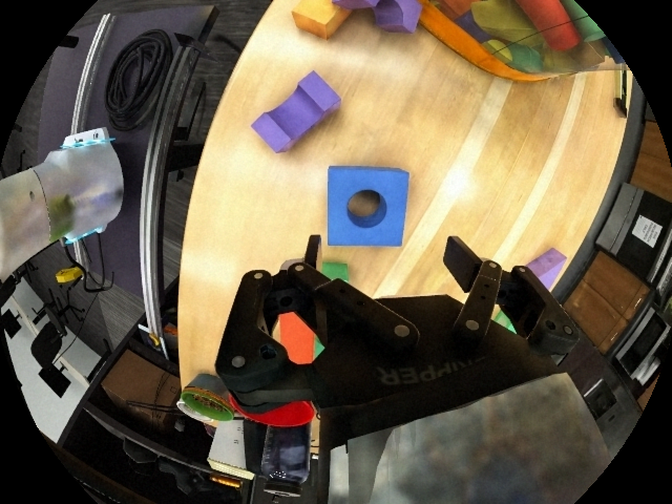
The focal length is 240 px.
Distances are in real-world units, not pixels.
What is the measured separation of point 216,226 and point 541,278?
1.488 feet

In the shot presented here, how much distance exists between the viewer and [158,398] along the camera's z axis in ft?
2.28

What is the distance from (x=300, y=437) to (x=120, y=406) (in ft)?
3.76

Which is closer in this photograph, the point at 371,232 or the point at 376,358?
the point at 376,358

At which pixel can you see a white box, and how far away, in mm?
(228,442), 403 mm

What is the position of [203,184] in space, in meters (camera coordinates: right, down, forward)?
(-0.155, -0.079, 0.242)

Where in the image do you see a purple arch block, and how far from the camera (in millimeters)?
(275, 124), 184 millimeters

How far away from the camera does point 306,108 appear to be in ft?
0.63

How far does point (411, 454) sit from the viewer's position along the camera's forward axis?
0.03 m

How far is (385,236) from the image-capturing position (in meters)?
0.23

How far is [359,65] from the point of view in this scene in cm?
19.0

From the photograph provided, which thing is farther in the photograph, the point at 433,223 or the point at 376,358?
the point at 433,223

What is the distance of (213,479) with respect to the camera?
54.7 cm

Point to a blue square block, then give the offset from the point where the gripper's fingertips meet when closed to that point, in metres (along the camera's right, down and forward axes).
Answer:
(376, 231), offset (0.006, -0.010, 0.065)

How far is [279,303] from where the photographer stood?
0.11 metres

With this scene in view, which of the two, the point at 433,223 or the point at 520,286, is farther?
the point at 433,223

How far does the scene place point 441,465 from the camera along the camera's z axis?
2.1 cm

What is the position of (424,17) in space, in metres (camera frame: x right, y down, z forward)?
(0.092, -0.242, 0.148)

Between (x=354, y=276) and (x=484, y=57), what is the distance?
0.30 metres

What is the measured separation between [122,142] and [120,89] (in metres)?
0.10
